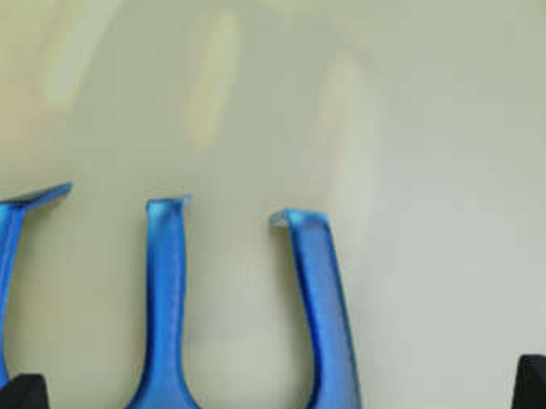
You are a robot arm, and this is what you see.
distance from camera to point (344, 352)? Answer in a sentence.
From where the picture was taken, point (344, 352) is about 19.1 cm away.

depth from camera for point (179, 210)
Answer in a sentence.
The z-distance from the camera to point (179, 210) is 19.8 cm.

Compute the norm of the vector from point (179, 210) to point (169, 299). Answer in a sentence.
The distance from point (179, 210) to point (169, 299) is 1.8 cm.

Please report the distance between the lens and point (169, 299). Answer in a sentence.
Along the camera's viewing axis, point (169, 299) is 19.3 cm out.

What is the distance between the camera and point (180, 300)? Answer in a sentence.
Point (180, 300) has a depth from the camera of 19.3 cm.

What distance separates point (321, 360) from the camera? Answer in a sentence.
From the viewpoint of this photo, point (321, 360) is 19.0 cm away.

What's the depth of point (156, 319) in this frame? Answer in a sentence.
Relative to the camera, point (156, 319) sits at a depth of 19.2 cm.

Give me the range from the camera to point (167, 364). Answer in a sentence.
The distance from the camera to point (167, 364) is 19.0 cm.

